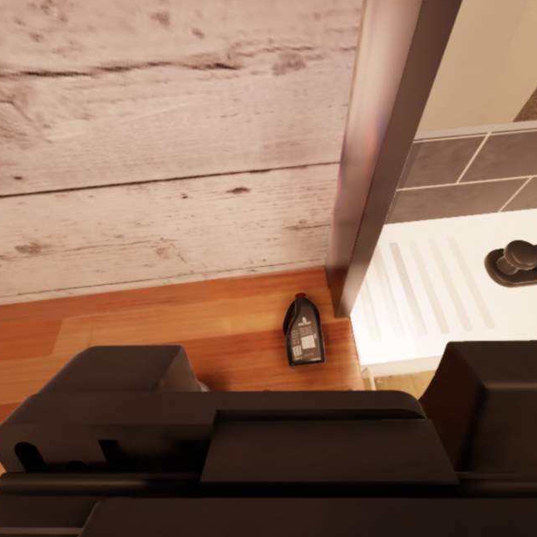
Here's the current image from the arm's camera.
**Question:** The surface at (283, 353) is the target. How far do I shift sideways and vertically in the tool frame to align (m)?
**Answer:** left 0.016 and down 0.023

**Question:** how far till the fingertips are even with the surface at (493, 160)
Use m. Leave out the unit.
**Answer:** 0.111

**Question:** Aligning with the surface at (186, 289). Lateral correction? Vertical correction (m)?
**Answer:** left 0.099 and up 0.006

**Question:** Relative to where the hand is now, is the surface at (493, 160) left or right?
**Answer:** right

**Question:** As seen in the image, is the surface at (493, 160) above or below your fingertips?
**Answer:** above

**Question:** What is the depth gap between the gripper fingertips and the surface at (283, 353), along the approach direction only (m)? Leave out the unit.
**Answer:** 0.056

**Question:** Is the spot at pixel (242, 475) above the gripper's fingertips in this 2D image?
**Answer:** no

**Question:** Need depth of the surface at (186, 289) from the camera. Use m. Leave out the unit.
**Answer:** 0.239

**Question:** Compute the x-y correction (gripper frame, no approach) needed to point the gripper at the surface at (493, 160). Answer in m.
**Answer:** right 0.136 and up 0.108

